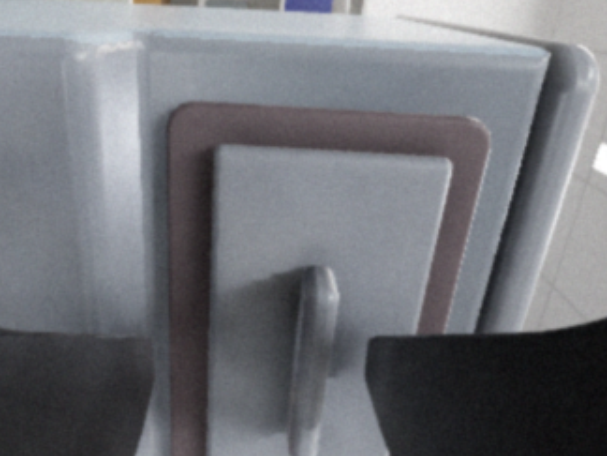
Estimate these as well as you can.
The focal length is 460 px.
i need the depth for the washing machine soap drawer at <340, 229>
0.103 meters

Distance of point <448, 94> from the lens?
0.098 meters

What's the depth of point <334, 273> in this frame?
0.108 meters

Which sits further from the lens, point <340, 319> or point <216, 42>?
point <340, 319>

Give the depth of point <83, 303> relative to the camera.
0.095 meters

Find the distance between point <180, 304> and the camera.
0.115 meters

